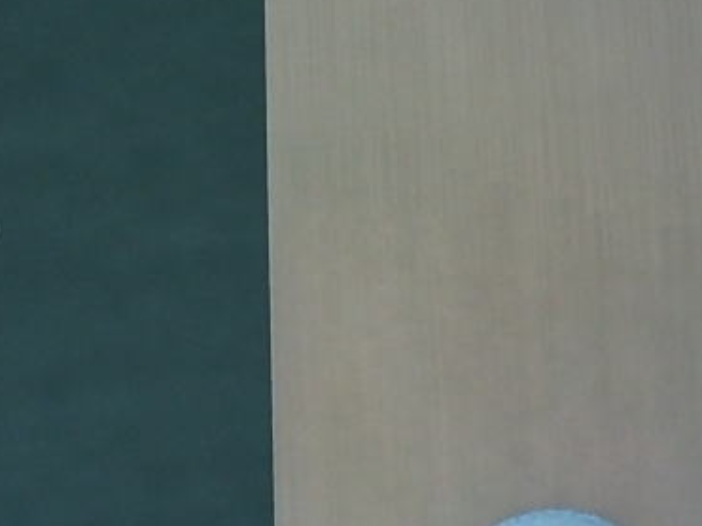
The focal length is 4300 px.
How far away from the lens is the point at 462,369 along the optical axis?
1.568 metres

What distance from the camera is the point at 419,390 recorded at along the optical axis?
5.138 feet

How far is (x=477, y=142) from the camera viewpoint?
1.607 m

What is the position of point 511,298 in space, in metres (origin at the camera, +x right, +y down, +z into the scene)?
(0.059, 0.013, 1.578)

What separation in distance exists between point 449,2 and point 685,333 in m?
0.167

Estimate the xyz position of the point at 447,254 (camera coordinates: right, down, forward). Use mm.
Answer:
(36, -3, 1588)

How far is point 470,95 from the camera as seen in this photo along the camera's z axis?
1.616m

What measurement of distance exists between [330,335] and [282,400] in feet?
0.100

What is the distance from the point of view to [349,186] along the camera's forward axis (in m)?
1.606

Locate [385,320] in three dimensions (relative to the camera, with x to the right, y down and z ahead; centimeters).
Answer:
(1.3, 2.1, 158.0)

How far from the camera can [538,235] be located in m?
1.587

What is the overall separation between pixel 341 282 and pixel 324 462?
7.2 centimetres

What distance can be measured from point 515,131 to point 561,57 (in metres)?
0.035

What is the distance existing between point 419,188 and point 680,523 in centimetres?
16.7

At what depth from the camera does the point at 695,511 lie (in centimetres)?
153.2

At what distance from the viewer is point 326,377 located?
5.161 ft

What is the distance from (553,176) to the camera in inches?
62.86

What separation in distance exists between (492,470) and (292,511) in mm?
74
